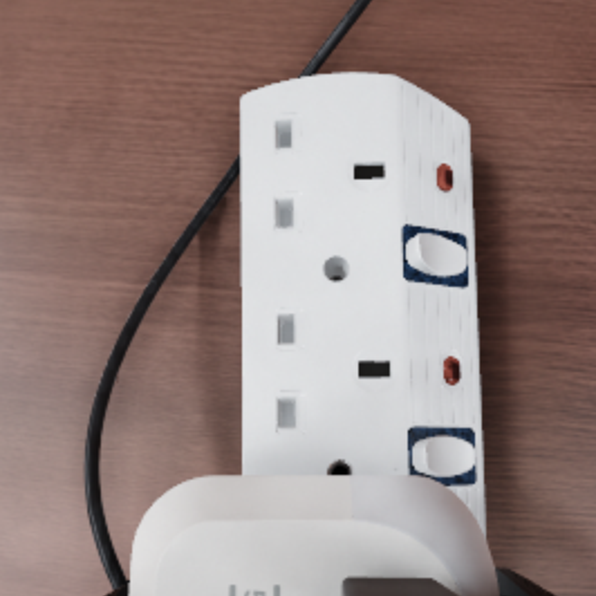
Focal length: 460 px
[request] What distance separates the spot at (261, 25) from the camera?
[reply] ~193 millimeters
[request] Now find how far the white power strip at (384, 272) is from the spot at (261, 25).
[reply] ~107 millimeters
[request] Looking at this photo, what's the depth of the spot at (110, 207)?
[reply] ~171 millimeters
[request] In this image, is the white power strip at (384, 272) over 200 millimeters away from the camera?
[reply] no
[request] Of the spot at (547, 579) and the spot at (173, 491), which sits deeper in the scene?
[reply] the spot at (547, 579)
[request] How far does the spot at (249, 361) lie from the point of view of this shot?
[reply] ~121 millimeters
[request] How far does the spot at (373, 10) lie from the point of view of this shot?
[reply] ~192 millimeters
